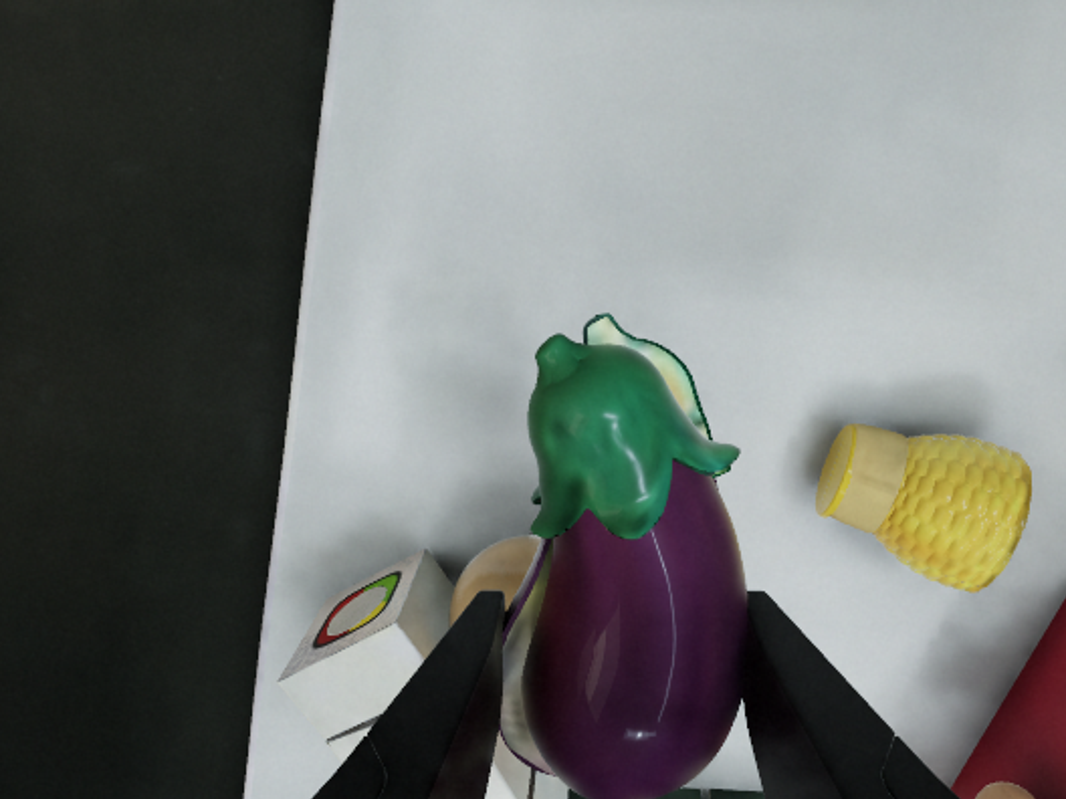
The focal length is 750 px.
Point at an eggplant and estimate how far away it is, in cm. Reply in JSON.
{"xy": [612, 616], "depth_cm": 10.7}
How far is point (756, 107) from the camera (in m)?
0.177
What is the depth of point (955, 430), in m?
0.203
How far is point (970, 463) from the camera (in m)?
0.177
